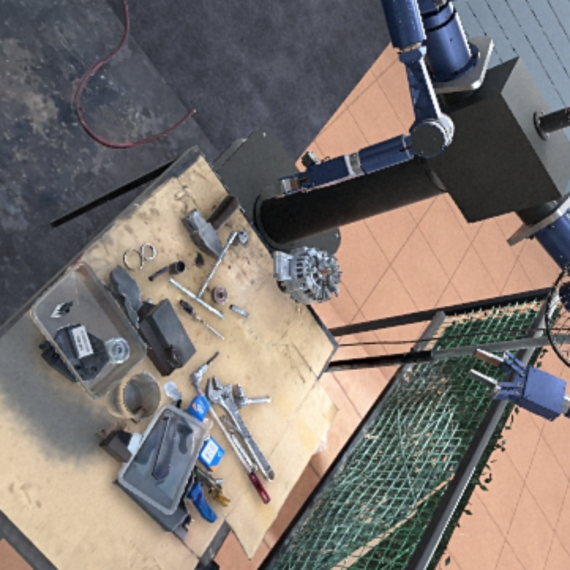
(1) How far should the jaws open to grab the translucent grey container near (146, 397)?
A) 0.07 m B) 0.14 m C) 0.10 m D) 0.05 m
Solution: C) 0.10 m
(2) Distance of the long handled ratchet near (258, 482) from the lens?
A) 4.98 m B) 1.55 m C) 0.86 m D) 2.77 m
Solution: B) 1.55 m
